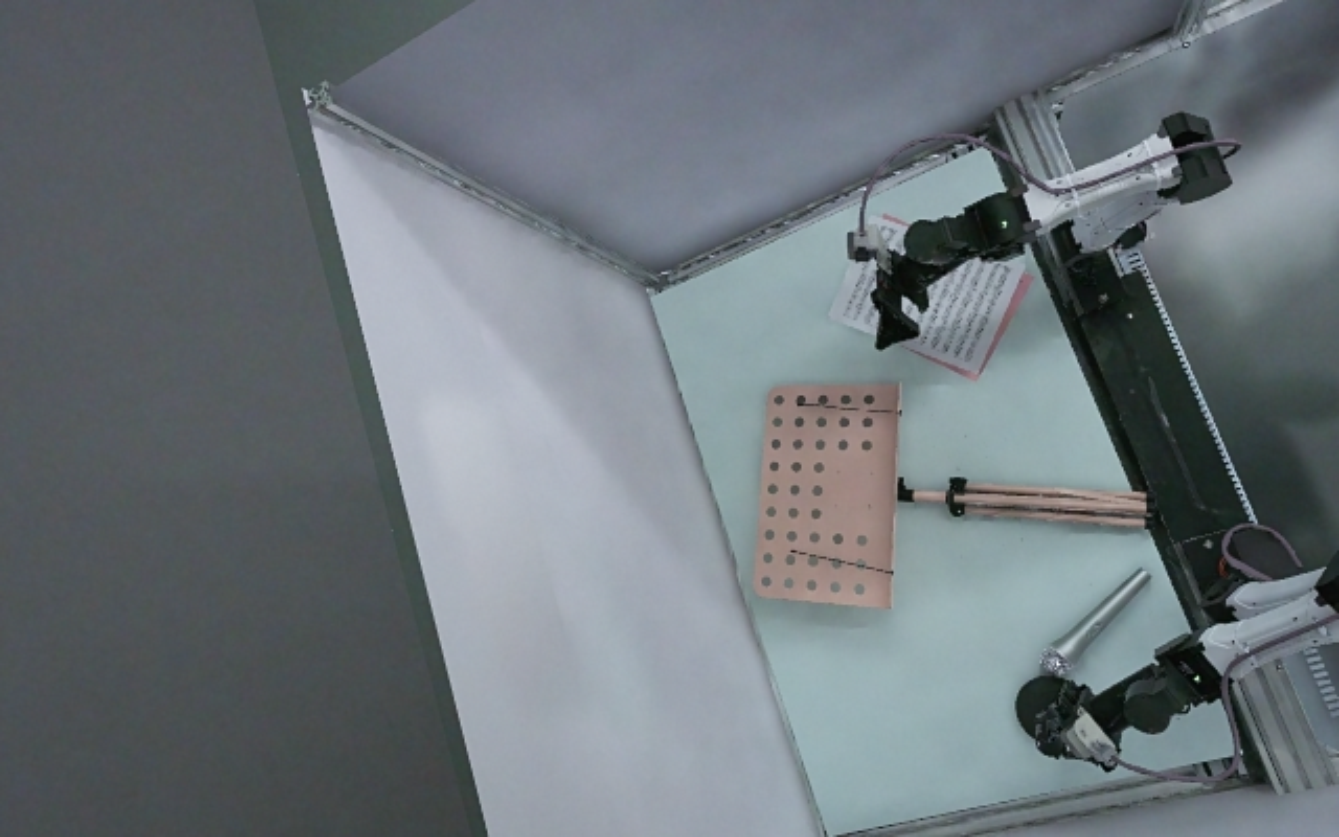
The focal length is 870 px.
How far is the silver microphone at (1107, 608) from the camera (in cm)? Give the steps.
Physical span ≈ 19.6 cm
Edge pixels: (1060, 655), (1145, 571)
Apparent span = √((1145 - 1060)² + (655 - 571)²) = 120 px
Distance from the camera = focal length × physical span / apparent span = 870 × 19.6 / 120 = 142.1 cm
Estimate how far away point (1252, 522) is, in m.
1.423
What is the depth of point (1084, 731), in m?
1.210
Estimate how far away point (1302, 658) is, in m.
1.372
